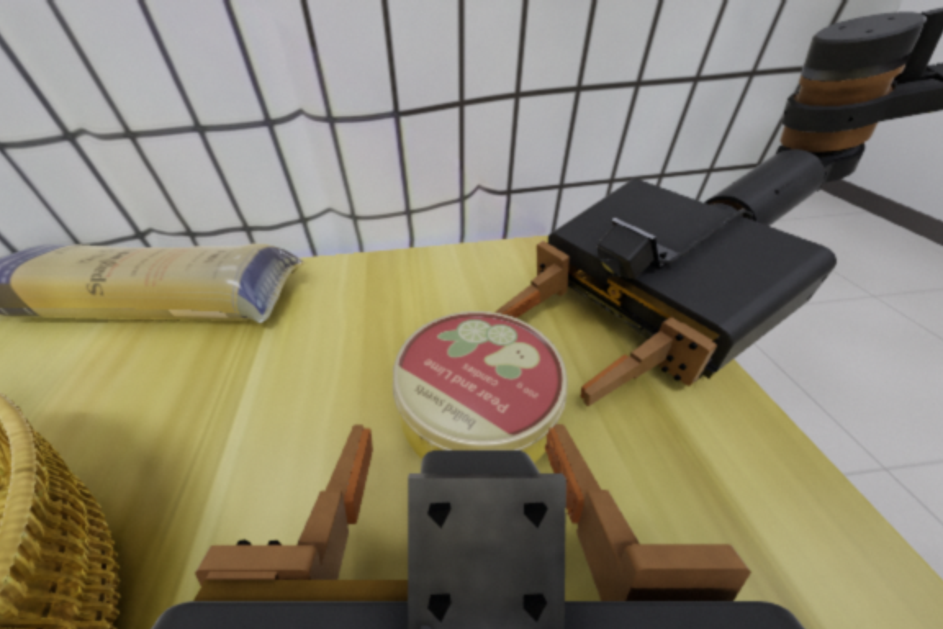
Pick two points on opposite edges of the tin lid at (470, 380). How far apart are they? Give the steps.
Real size ≈ 9.5 cm
Opposite edges: (392, 380), (568, 380)
Size in pixels = 568 - 392 = 176 px
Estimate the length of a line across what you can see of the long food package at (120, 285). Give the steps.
Real size ≈ 5.9 cm
Opposite edges: (120, 247), (120, 319)
Size in pixels = 319 - 247 = 72 px
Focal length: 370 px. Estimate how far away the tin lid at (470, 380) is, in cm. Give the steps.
Depth = focal length · real size / size in pixels = 370 · 9.5 / 176 = 20.0 cm
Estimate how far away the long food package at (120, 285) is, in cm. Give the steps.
Depth = focal length · real size / size in pixels = 370 · 5.9 / 72 = 30.3 cm
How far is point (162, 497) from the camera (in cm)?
19.9
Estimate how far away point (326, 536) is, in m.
0.103
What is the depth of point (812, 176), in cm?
26.5
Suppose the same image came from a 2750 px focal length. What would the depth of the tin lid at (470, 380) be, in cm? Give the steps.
Depth = focal length · real size / size in pixels = 2750 · 9.5 / 176 = 148.4 cm
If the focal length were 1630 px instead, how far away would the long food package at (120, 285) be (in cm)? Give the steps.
Depth = focal length · real size / size in pixels = 1630 · 5.9 / 72 = 133.6 cm
